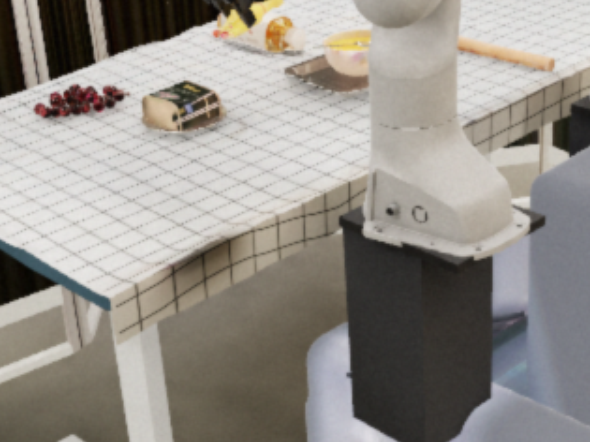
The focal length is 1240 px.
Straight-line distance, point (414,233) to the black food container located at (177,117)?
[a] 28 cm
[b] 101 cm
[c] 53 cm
c
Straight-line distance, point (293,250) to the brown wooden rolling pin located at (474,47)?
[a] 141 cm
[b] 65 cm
b
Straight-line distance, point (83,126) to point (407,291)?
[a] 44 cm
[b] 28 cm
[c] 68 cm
c
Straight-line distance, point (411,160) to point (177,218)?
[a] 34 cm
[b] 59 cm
a
